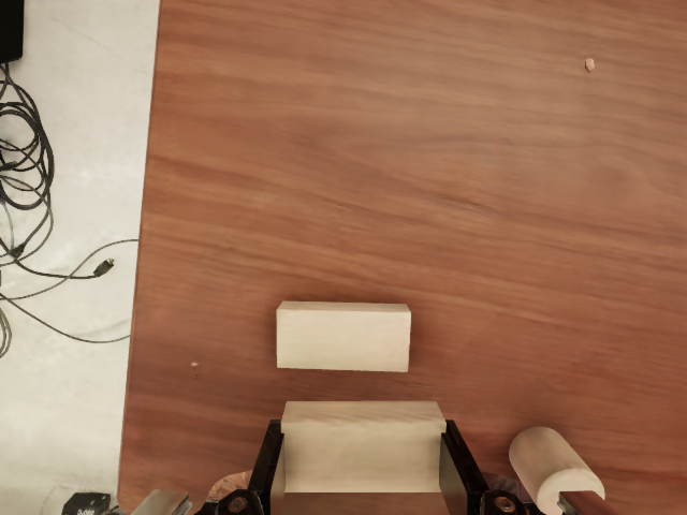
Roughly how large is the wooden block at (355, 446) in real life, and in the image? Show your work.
Real size ≈ 5.7 cm
Endpoints: (284, 446), (439, 446)
Apparent size = 439 - 284 = 155 px
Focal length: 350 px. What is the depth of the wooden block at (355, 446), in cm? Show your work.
Depth = focal length * real size / apparent size = 350 * 5.7 / 155 = 12.9 cm
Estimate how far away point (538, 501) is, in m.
0.153
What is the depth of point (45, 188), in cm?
90.1
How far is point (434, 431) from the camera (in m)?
0.129
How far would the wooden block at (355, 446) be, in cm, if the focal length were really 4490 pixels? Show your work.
Depth = focal length * real size / apparent size = 4490 * 5.7 / 155 = 165.1 cm
